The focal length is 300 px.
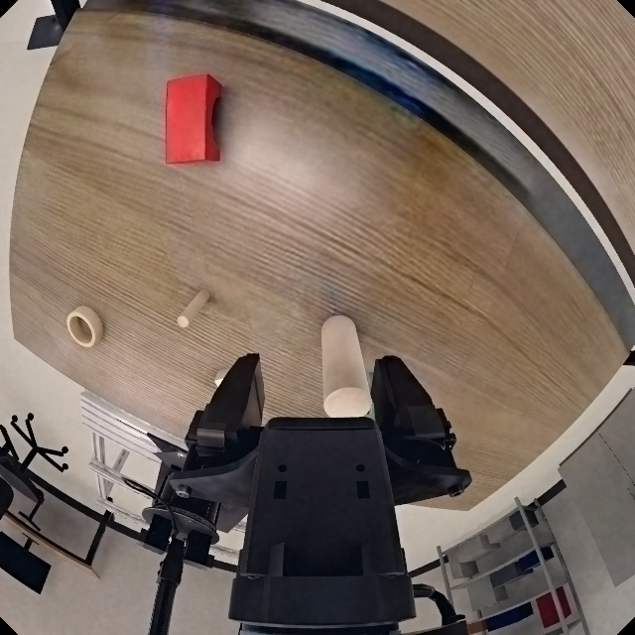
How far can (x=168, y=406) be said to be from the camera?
11.74 inches

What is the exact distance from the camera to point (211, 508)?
1.097 ft

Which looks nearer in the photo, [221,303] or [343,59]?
[343,59]

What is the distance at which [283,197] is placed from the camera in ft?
0.666

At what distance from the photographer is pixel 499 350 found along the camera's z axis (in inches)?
10.46

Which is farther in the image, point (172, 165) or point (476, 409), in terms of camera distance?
point (476, 409)

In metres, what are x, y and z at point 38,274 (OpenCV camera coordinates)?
(-0.301, -0.046, 0.222)

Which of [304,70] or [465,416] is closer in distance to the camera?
[304,70]

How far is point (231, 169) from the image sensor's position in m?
0.192

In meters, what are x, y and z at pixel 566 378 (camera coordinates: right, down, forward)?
(0.321, 0.079, 0.289)

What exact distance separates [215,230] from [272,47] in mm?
147

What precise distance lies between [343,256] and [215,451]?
17.2 cm

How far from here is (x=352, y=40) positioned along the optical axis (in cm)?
14.9

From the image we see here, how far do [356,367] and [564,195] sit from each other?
0.247 metres

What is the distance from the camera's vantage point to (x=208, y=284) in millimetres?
233

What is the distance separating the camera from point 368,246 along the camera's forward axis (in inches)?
8.66

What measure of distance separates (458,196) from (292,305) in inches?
6.24
